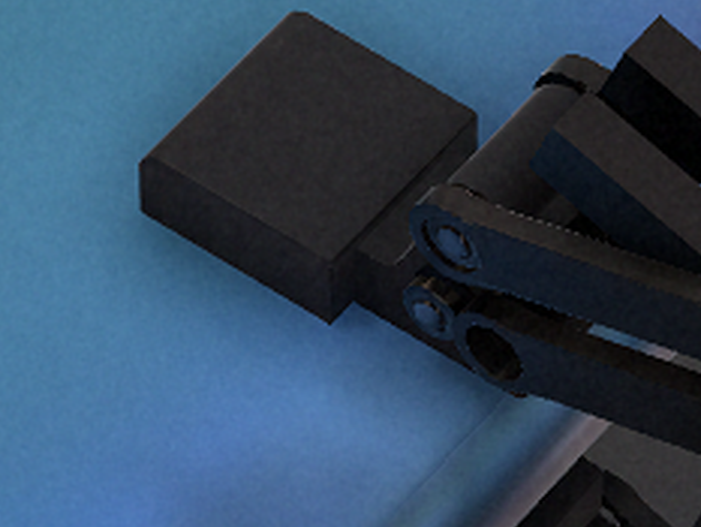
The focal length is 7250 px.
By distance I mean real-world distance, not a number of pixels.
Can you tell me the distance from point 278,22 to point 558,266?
52 millimetres

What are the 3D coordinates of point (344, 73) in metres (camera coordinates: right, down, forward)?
(0.000, -0.014, 0.543)

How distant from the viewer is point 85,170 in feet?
1.80

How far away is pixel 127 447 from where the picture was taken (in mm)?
531

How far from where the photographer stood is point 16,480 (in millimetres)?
529

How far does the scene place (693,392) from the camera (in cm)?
51.3

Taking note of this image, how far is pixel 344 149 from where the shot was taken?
1.767 ft

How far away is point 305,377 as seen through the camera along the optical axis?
1.755ft

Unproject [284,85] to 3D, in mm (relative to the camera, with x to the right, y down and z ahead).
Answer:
(-5, -13, 542)

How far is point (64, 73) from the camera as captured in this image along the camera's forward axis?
1.815 ft

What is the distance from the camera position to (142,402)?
0.53m

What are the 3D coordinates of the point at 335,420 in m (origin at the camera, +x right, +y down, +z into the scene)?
(-0.001, 0.011, 0.533)

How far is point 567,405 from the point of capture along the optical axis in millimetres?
524
